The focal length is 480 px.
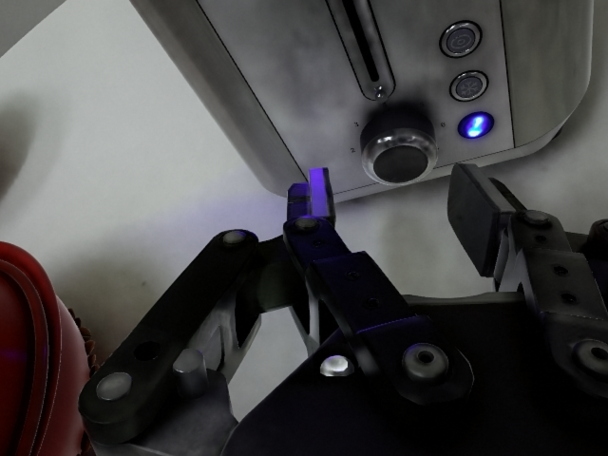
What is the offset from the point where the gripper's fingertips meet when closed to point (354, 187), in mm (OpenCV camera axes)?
(-8, -3, 31)

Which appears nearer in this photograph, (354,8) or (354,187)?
(354,8)

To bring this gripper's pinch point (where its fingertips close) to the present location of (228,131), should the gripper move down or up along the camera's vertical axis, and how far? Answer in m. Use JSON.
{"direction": "up", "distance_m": 0.025}

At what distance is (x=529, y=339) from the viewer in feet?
0.287

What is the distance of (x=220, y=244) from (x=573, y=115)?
6.73 inches

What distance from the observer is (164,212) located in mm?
279

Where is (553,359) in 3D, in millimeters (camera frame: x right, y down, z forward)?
(38, 20, 72)

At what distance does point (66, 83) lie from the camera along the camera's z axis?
15.89 inches

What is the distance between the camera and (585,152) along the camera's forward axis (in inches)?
7.68

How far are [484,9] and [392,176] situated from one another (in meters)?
0.061

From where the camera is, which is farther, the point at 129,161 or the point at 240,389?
the point at 129,161

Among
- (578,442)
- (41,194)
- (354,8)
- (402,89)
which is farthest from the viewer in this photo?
(41,194)

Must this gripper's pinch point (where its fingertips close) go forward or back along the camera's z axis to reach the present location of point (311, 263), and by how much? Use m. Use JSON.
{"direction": "back", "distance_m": 0.069}

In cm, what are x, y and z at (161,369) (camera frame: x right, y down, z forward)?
(-2.4, 2.3, 8.0)

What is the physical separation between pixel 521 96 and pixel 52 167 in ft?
1.043

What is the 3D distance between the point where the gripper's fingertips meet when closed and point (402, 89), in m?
0.034

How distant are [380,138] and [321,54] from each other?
0.111ft

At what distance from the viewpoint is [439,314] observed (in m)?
0.093

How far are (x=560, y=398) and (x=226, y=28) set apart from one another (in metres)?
0.127

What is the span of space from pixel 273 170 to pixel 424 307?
0.115 metres

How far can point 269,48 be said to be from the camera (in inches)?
5.85

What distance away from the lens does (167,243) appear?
0.266 meters

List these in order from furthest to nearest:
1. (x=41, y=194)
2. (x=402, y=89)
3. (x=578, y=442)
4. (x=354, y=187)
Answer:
(x=41, y=194), (x=354, y=187), (x=402, y=89), (x=578, y=442)

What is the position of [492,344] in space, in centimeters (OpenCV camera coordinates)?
(3.4, 2.1, 8.6)

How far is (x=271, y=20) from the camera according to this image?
0.141 m

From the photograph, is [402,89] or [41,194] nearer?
[402,89]

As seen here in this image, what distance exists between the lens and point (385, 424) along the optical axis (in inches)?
2.82
